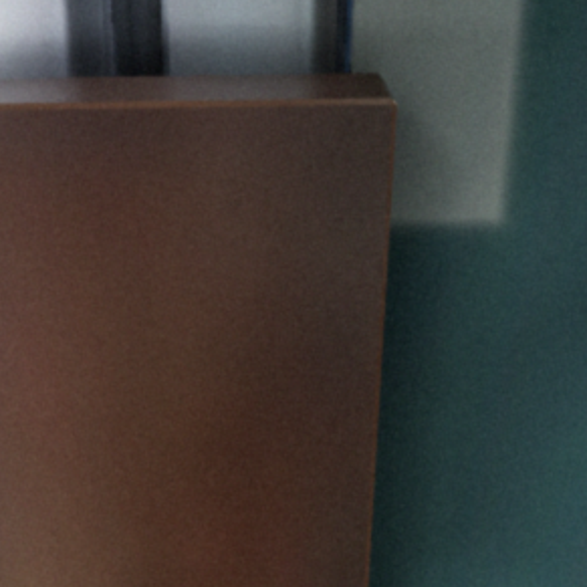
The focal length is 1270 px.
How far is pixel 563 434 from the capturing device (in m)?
0.15

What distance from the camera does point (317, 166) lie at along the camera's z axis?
126mm

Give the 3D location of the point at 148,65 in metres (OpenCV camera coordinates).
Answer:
(-0.016, -0.025, 0.143)

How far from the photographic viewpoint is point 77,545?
14.2cm

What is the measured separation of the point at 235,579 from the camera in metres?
0.14

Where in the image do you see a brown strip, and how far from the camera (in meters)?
(71,333), 0.131 meters

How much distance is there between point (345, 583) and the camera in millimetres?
147

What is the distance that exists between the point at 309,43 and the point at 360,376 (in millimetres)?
35

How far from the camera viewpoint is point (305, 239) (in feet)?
0.42

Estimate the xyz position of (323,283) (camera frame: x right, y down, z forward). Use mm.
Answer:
(3, -1, 131)

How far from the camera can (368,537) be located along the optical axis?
144 millimetres

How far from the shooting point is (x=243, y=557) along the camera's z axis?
144 mm
